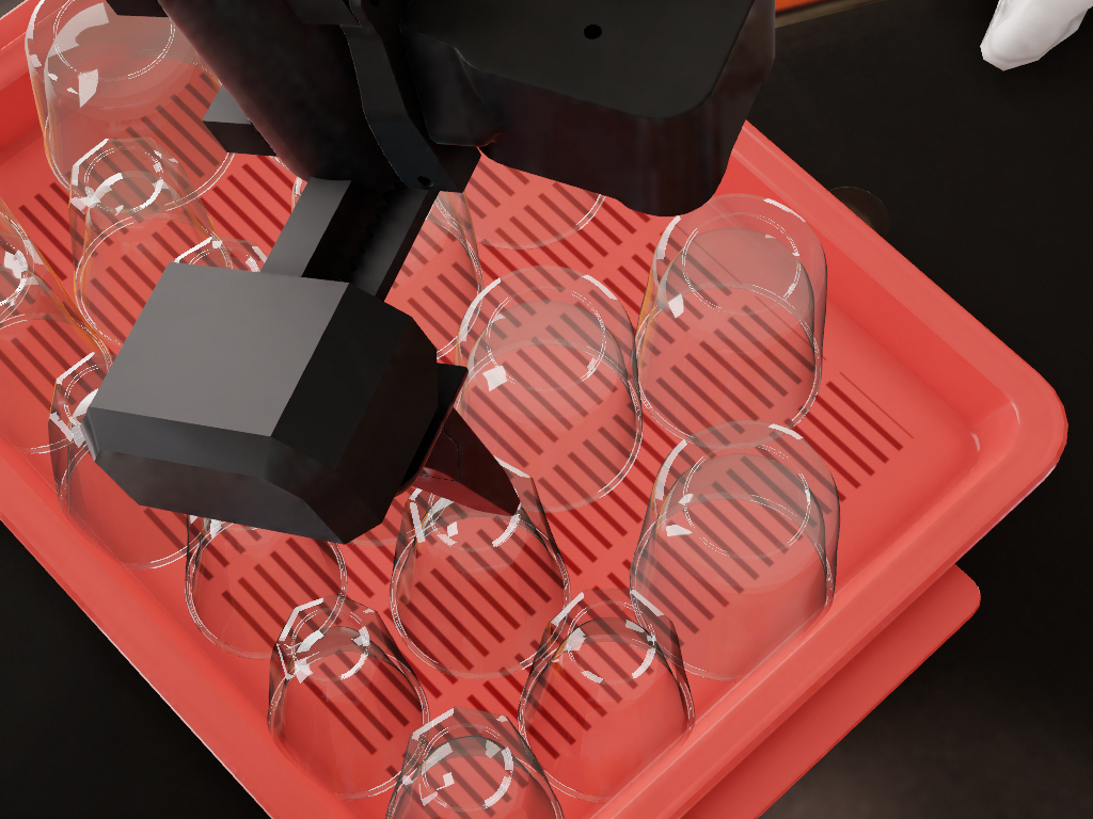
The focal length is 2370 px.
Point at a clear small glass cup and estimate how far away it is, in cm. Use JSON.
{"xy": [740, 486], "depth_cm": 60.4}
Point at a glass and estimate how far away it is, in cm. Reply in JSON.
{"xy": [604, 741], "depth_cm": 59.6}
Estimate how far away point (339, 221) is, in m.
0.45
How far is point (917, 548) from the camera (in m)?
0.64
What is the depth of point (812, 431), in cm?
67.4
